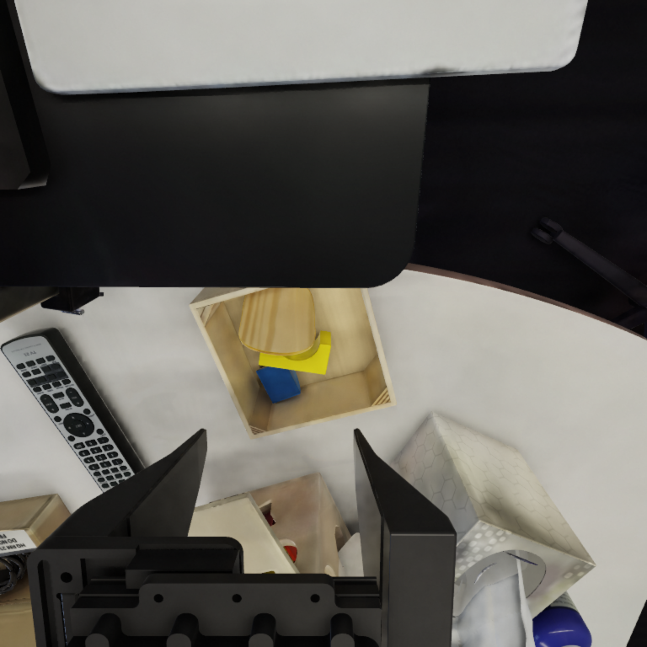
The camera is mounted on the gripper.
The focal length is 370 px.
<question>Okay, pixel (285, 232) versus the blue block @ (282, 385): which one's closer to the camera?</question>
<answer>Pixel (285, 232).</answer>
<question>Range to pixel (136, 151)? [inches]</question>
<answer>About 6.2 inches.</answer>
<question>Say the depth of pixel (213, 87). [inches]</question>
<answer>About 5.6 inches.</answer>
